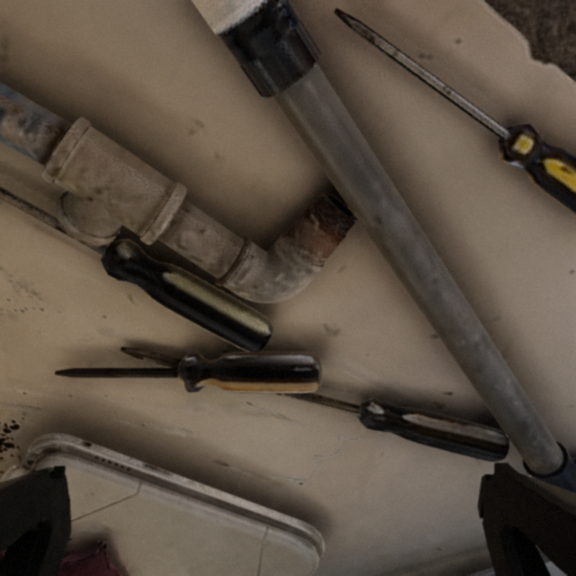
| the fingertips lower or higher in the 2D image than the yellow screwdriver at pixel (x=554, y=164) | lower |
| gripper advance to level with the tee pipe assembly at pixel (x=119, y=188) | 14.2 centimetres |
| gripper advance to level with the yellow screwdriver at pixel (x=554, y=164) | 14.5 centimetres |
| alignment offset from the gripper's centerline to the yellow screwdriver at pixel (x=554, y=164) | right: 11.5 centimetres, up: 5.7 centimetres |
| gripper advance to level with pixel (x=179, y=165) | 17.1 centimetres |
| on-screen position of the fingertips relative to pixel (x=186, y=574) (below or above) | above |
